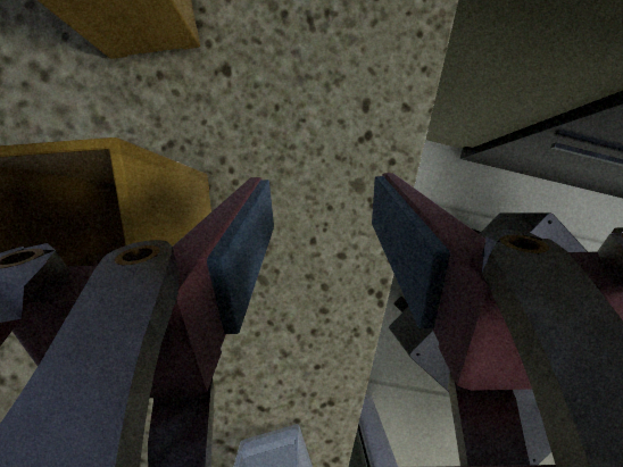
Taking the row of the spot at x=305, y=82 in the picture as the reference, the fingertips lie below it.
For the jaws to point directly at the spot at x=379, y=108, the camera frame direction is up.
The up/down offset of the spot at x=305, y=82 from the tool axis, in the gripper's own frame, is 51 mm up.
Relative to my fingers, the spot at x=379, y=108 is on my right.
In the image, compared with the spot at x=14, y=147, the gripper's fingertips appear lower.
